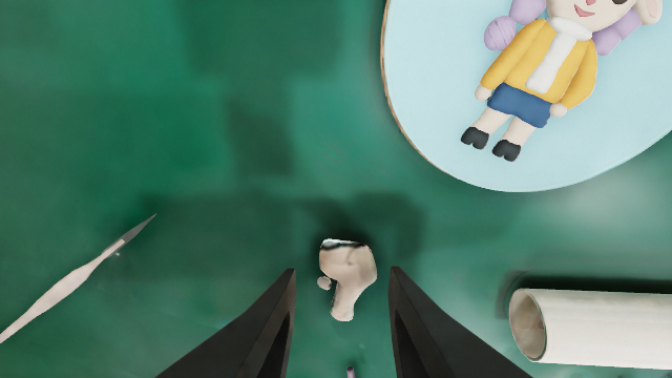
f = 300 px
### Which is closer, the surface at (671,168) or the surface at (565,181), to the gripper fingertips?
surface at (565,181)

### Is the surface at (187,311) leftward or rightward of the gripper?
left

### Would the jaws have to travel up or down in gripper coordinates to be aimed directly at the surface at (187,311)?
down

